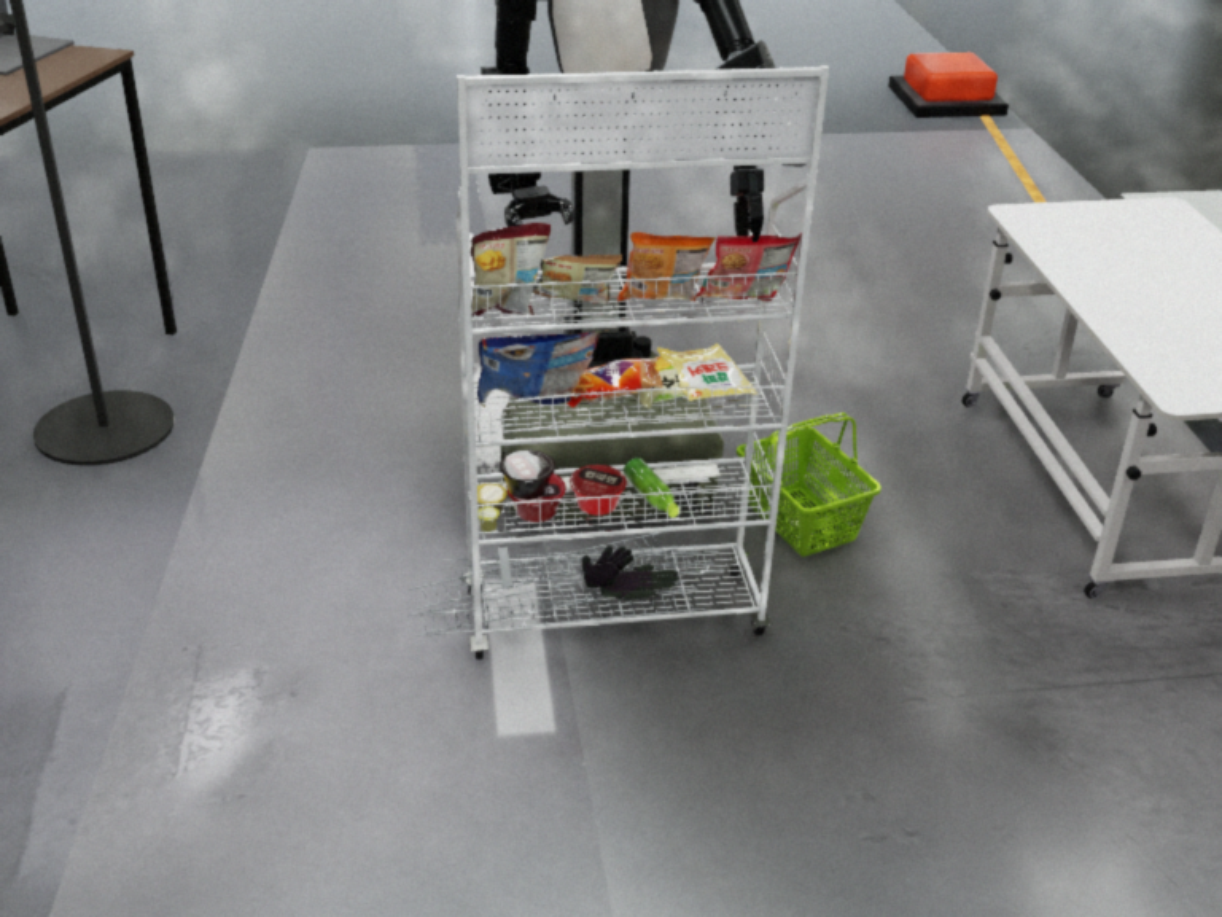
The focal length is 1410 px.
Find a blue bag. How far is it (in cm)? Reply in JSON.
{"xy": [538, 358], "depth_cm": 293.7}
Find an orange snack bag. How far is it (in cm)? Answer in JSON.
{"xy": [677, 260], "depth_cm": 283.9}
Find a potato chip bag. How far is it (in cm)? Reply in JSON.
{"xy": [513, 265], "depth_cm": 279.2}
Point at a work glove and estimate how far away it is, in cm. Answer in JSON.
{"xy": [632, 586], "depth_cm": 341.1}
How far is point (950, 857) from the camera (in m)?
2.891
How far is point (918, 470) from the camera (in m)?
4.093
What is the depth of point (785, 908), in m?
2.775
